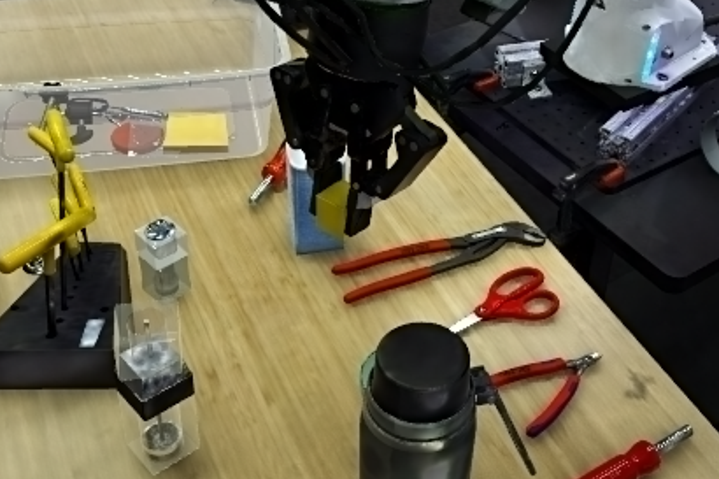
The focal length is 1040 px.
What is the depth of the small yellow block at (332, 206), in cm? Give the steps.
Real span ~ 3.5 cm
Edge pixels: (331, 234), (333, 184)
Span in pixels = sqrt((333 - 331)**2 + (234 - 184)**2) = 50 px
Distance from the camera = focal length * real span / span in pixels = 1040 * 3.5 / 50 = 72.8 cm
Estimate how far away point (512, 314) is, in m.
1.059
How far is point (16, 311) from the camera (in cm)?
96.8
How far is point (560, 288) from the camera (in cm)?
111.0
